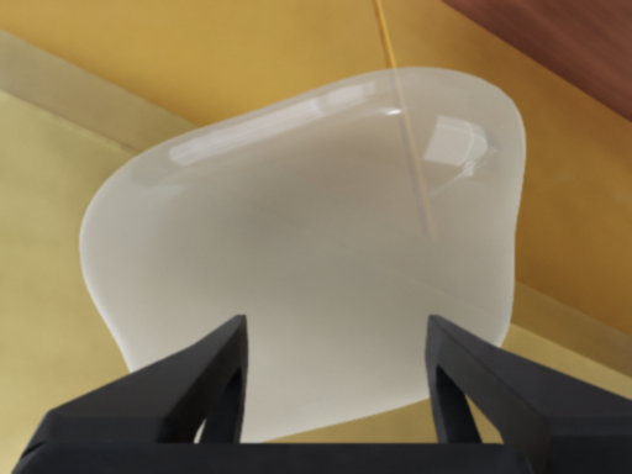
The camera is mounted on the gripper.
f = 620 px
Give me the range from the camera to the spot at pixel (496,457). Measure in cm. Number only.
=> 8.2
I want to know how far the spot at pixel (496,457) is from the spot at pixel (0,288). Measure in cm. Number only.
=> 15.1
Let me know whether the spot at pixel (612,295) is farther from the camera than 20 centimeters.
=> yep
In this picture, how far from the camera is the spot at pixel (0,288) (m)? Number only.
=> 0.179
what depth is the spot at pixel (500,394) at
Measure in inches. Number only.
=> 4.2
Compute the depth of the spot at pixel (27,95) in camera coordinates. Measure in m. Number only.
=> 0.143
